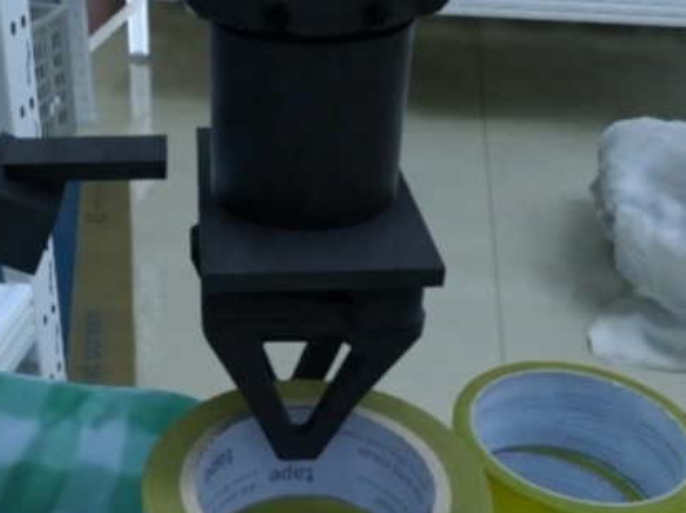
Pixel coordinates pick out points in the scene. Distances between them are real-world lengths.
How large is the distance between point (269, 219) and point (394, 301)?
4.3 centimetres

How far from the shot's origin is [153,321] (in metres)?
1.352

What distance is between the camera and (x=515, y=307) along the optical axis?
4.782 feet

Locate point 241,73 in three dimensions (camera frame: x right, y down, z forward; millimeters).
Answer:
(-28, -49, 254)

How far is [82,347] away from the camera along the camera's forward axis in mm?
1085

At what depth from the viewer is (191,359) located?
1275 millimetres

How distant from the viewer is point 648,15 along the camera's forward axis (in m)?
1.817

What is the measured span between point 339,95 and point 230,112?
0.104 ft

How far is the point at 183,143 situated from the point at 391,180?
5.644ft

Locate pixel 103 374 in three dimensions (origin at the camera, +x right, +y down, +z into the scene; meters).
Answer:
(-0.274, 0.135, 1.043)

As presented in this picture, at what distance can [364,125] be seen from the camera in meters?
0.261

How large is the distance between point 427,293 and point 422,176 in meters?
0.440

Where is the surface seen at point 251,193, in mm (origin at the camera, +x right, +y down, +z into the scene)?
(-27, -18, 269)

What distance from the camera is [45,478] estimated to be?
0.423 metres

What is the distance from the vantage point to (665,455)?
37.9 cm

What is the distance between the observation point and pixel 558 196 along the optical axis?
5.965 ft
